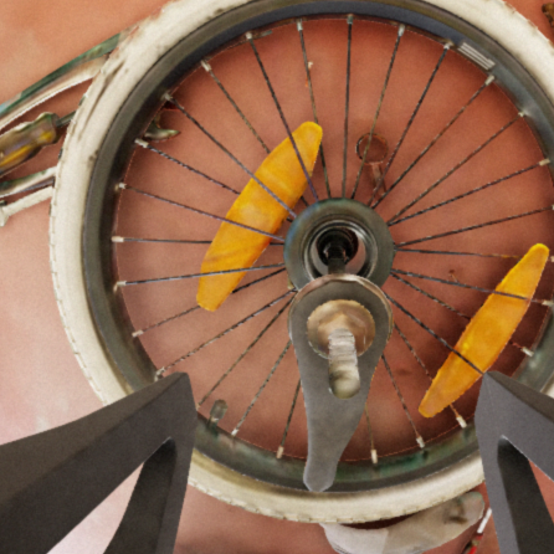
Question: In this image, which is closer: the point at (85, 149) or the dirty rag at (422, 524)?
Answer: the point at (85, 149)

Question: Tell me if the metal bike component at (333, 364) is nearer to the camera than 34 centimetres. Reply YES or NO.
Answer: YES

Question: Compute the depth of the point at (124, 318) in camera coordinates. Roughly is fine. Don't use digits.
Answer: twenty-eight centimetres

Question: Need depth of the point at (486, 367) from the camera. Roughly is fine. Don't use digits.
Answer: twenty-six centimetres

Question: How far away does the point at (342, 147) sit from the point where this was shot? Roughly is fine. Don't use digits.
Answer: twenty-eight centimetres

